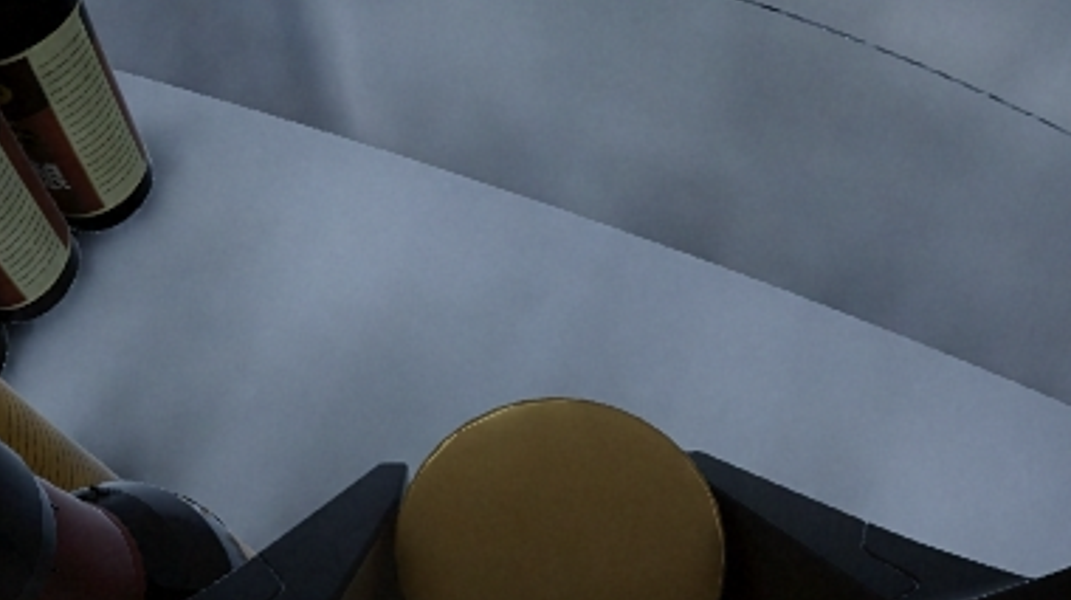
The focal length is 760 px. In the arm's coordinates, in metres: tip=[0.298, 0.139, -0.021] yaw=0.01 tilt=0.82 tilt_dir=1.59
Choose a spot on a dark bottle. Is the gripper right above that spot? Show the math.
Dark bottle: at (80, 133)
Going straight down, the gripper lands at: (516, 542)
Gap right in the image ≈ -0.208 m
Gap up in the image ≈ 0.236 m
Image right, in the arm's axes = (cos(yaw), sin(yaw)) = (cos(0.01), sin(0.01)) = (1.000, 0.010)
Image up, in the arm's axes = (-sin(yaw), cos(yaw)) = (-0.010, 1.000)
Move = gap right · image right + gap up · image up = -0.208 · (1.000, 0.010) + 0.236 · (-0.010, 1.000) = (-0.210, 0.234) m
Goal = tip + move = (0.298, 0.139) + (-0.210, 0.234) = (0.088, 0.373) m
Distance to move = √((-0.210)² + 0.234²) = 0.314 m
Lined up (within 0.02 m)? 0.314 ≥ 0.02, so no
